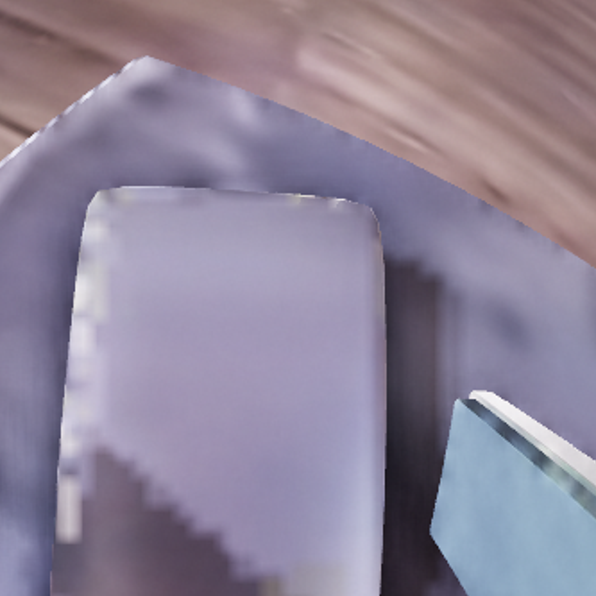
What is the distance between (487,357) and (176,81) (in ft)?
0.283

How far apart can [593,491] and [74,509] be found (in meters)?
0.071

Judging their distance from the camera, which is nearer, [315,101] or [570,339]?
[570,339]

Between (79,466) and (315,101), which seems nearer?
(79,466)

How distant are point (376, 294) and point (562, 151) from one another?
221 mm

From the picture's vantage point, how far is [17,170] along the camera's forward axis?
10.9 centimetres

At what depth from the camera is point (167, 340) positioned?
0.090 meters

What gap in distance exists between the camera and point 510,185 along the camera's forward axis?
25.5 centimetres

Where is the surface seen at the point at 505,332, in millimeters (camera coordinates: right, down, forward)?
(42, 6, 114)

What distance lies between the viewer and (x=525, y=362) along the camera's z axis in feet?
0.369

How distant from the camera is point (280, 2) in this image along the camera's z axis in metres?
0.273

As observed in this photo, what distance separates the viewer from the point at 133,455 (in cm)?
8.4

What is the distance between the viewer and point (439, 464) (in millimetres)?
103

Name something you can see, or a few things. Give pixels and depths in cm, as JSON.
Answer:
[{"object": "rounded rectangular block", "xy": [267, 414], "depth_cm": 8.9}]

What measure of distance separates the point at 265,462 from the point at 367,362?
0.076ft

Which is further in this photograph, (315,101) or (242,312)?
(315,101)

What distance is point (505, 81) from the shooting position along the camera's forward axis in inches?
10.97

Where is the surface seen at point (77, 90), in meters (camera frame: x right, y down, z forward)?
(-0.093, -0.095, 0.238)
